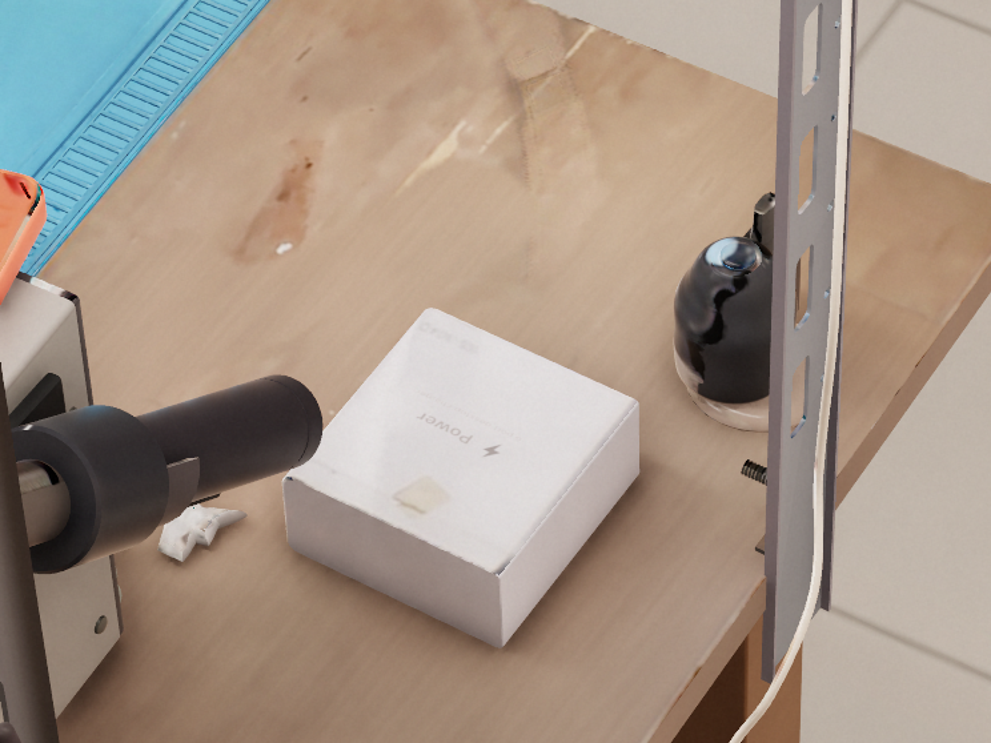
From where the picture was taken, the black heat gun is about 1.49m away.
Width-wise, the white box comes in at 0.09m.
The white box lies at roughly 1.68m from the camera.
